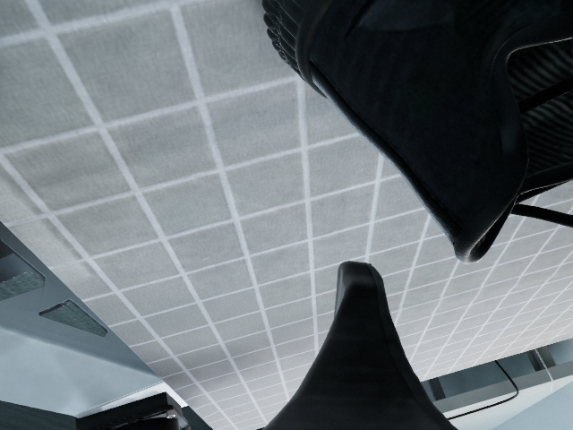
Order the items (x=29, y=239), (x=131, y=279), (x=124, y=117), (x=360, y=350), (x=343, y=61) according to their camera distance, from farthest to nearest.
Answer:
1. (x=131, y=279)
2. (x=29, y=239)
3. (x=124, y=117)
4. (x=343, y=61)
5. (x=360, y=350)

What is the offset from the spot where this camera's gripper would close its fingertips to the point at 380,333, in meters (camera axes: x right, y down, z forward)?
(-0.025, -0.001, -0.035)

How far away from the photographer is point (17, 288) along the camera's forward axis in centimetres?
185.5

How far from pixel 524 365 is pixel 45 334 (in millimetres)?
1641

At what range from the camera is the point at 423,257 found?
43.0 cm

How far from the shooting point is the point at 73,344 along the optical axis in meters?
0.504

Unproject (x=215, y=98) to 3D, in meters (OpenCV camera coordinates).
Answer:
(-0.027, -0.044, 0.225)

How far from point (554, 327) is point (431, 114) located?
2.428 ft

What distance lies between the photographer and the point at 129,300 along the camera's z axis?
0.359 metres

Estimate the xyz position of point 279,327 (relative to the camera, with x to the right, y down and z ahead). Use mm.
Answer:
(-5, 91, 478)

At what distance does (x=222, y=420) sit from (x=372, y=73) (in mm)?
655

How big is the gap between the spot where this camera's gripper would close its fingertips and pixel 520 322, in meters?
0.637

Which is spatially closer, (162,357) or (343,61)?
(343,61)

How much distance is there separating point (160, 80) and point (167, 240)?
0.118m

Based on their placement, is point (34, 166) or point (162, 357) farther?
point (162, 357)

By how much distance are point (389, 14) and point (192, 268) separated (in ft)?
0.753

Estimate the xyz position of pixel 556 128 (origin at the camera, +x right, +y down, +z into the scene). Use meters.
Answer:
(0.085, -0.027, 0.186)

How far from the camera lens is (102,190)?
0.255 metres

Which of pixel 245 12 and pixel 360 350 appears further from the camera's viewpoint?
pixel 245 12

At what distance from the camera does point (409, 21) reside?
0.457 ft

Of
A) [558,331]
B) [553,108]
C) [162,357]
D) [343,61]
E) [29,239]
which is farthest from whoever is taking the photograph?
[558,331]

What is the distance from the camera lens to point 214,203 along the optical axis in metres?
0.289

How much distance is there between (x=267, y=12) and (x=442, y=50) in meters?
0.064

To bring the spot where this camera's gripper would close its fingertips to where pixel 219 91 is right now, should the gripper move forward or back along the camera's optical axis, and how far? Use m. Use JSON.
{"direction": "forward", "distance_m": 0.100}

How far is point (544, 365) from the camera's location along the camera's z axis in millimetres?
1291

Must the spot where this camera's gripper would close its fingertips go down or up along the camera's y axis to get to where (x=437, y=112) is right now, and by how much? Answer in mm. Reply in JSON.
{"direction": "up", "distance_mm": 41}

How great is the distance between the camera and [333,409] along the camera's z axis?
0.211ft
